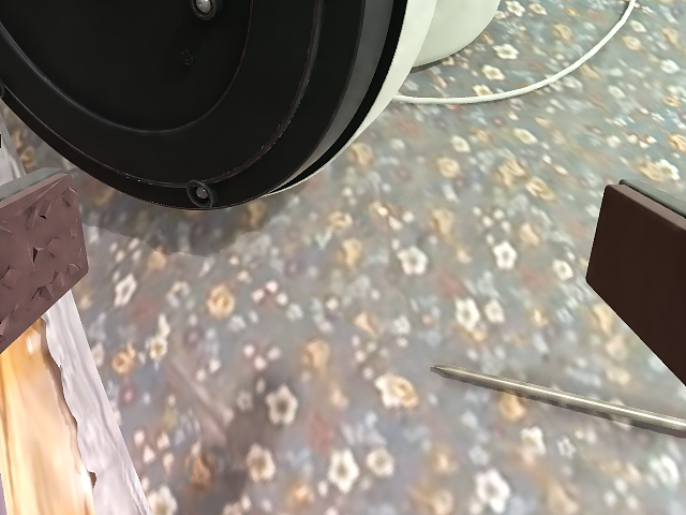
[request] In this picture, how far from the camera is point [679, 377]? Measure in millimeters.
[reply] 73
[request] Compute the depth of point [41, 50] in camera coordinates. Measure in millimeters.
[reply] 198
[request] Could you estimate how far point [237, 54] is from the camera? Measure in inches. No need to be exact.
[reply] 6
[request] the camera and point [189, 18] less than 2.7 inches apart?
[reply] No.
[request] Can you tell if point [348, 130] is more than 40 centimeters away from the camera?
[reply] No.
